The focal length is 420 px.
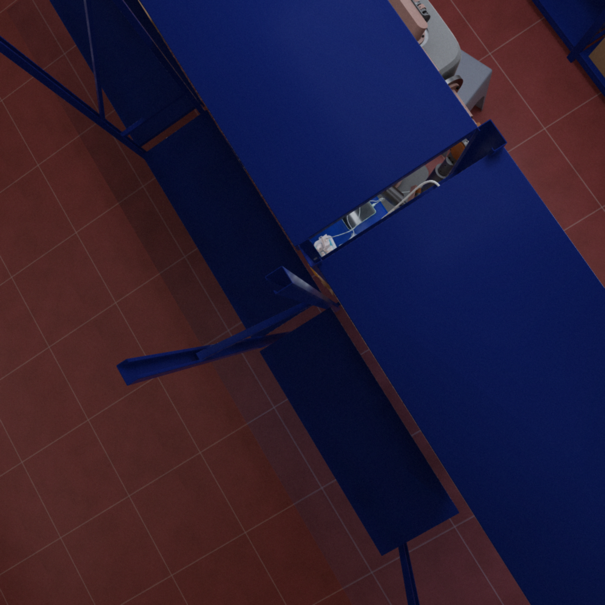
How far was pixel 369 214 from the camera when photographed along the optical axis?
1953 mm

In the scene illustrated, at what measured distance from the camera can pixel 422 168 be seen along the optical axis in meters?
2.71

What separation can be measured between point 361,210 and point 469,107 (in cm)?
101.3

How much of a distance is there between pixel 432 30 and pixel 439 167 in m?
0.43

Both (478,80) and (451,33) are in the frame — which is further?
(478,80)

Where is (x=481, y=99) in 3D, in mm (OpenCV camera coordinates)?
(1099, -1247, 2584)

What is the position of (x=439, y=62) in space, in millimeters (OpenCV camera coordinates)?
(444, -777, 1361)

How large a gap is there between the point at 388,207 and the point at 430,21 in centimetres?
139.3

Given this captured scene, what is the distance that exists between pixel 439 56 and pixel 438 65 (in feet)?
0.09

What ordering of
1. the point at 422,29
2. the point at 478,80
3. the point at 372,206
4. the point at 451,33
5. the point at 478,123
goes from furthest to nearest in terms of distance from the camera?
1. the point at 478,80
2. the point at 372,206
3. the point at 478,123
4. the point at 451,33
5. the point at 422,29

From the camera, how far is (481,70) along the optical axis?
88.72 inches

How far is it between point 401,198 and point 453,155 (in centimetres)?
27.5

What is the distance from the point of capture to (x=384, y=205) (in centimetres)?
272.8

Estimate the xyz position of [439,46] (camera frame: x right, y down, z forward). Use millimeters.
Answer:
(444, -830, 1364)

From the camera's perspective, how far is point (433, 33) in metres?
1.37

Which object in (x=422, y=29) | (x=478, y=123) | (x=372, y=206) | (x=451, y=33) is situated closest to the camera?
(x=422, y=29)

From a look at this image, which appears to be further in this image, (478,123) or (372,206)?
(372,206)

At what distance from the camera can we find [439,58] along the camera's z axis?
1362 mm

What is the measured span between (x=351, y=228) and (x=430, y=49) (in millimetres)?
780

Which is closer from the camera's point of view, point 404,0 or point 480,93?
point 404,0

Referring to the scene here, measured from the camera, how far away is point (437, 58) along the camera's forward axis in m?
1.36

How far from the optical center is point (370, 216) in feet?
6.41

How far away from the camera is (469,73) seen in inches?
89.02
